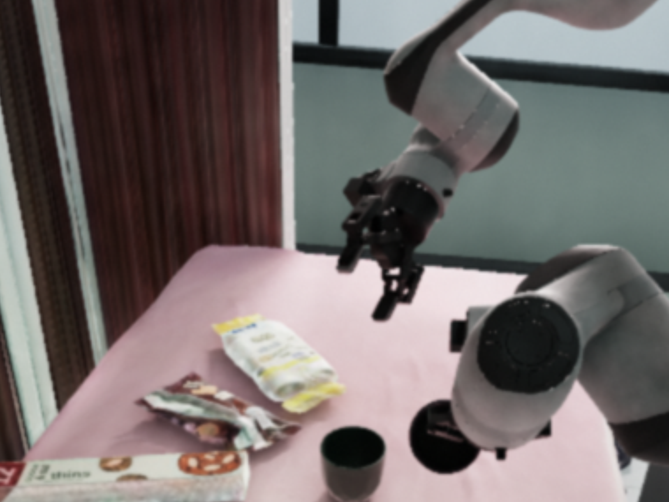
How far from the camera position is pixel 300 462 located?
3.115ft

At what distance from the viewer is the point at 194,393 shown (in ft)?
3.383

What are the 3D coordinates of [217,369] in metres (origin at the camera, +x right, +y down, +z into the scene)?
(-0.169, 0.174, 1.130)

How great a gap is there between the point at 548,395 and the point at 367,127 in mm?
2334

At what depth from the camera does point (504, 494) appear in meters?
0.894

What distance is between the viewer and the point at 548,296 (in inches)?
20.43

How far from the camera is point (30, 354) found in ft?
3.585

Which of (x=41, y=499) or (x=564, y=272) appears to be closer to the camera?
(x=564, y=272)

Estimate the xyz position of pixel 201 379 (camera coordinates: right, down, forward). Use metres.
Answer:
(-0.181, 0.178, 1.067)

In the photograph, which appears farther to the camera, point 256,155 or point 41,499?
point 256,155

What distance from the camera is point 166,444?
97.8cm

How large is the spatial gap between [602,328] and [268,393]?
1.953 ft

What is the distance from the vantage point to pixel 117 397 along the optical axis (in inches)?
42.07

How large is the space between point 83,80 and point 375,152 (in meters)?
1.578

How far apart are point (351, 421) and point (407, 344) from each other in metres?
0.216

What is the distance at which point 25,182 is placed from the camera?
1.099 metres

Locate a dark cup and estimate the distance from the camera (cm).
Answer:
[352, 457], 92.0 cm

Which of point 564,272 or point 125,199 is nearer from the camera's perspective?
point 564,272
